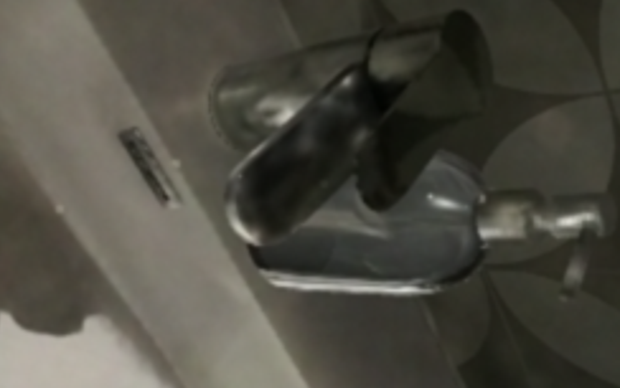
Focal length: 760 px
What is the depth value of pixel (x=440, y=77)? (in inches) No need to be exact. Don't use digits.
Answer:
Twelve inches.
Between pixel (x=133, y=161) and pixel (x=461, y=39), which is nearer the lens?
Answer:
Pixel (x=461, y=39).
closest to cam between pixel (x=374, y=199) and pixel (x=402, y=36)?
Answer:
Pixel (x=374, y=199).
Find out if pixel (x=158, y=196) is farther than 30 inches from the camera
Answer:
Nope.
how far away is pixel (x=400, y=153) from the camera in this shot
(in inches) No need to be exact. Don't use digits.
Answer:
Eleven inches.
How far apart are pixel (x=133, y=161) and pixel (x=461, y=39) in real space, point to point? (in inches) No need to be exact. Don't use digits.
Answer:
Seven inches.
